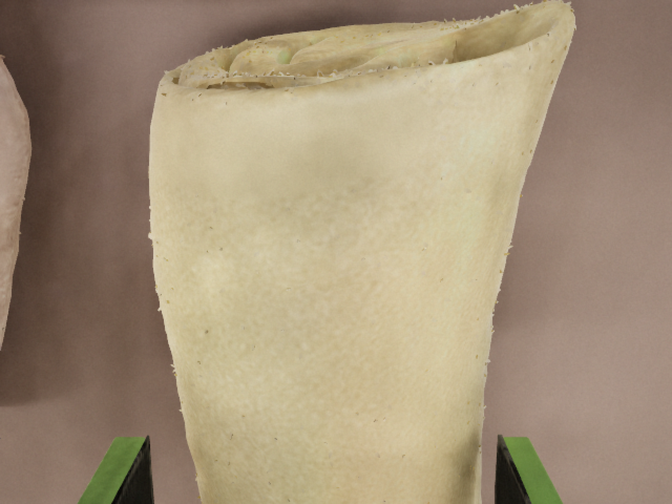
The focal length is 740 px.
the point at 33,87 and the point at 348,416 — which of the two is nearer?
the point at 348,416

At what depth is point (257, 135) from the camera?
0.127 m

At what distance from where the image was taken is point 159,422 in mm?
251

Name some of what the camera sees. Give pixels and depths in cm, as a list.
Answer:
- yellow rolled towel (377, 180): 12.5 cm

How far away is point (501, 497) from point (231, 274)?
87 mm

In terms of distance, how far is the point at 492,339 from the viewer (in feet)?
0.839

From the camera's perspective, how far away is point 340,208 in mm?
128

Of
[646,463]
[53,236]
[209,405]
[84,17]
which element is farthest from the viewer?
[646,463]

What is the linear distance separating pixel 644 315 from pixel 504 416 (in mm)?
61

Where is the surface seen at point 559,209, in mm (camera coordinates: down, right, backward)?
(-14, 72, -238)

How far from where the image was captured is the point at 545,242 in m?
0.242

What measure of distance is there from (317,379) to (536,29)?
79 millimetres

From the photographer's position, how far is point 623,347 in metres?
0.265

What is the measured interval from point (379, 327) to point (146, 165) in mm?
105

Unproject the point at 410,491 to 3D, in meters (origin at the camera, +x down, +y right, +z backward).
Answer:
(0.052, 0.016, -0.161)

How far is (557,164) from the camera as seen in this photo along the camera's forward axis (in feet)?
0.758

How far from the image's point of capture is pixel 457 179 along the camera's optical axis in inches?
5.08

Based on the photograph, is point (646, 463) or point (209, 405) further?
point (646, 463)
